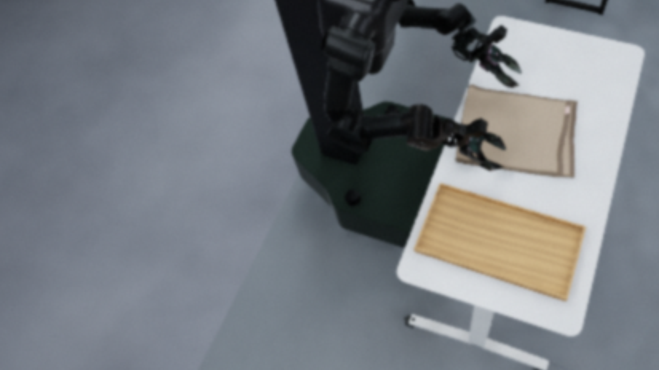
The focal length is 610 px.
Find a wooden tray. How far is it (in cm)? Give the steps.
Pixel: (517, 235)
Opposite edges: (429, 216), (574, 263)
Span in the image = √((574 − 429)² + (263 − 216)²) = 152 px
Actual span ≈ 48.7 cm
Distance = focal length × actual span ÷ span in the image = 610 × 48.7 ÷ 152 = 195.4 cm
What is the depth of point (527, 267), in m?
1.94
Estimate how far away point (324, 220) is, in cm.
295.7
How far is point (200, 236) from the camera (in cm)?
295.0
